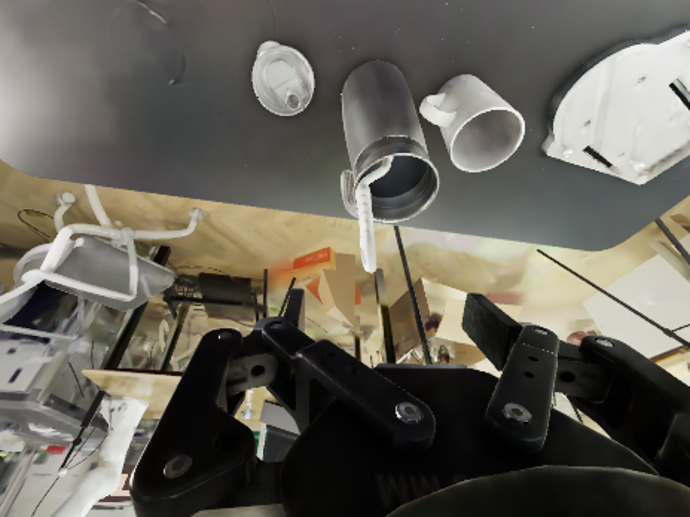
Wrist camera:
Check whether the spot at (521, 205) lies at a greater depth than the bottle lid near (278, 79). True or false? True
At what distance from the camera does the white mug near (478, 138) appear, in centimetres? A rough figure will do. 44 cm
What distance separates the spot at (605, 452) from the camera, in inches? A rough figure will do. 3 in
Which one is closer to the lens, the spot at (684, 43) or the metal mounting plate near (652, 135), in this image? The spot at (684, 43)
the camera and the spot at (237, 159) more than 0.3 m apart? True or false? True
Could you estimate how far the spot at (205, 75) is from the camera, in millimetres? 402 mm
